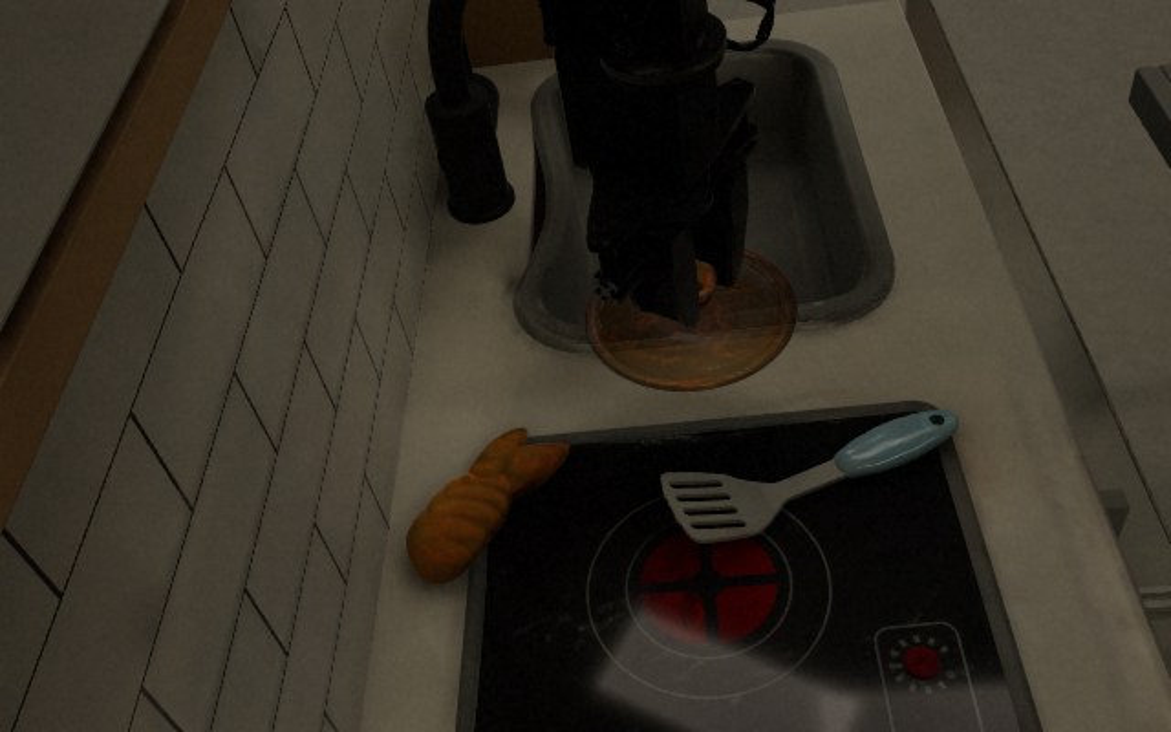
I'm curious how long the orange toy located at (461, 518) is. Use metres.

0.070 metres.

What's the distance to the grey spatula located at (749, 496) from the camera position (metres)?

Depth: 0.438 metres.

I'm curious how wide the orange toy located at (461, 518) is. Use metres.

About 0.026 metres, judging by the image.

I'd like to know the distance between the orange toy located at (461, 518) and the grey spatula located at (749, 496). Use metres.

Just about 0.113 metres.

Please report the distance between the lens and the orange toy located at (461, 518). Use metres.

The orange toy located at (461, 518) sits about 0.438 metres away.

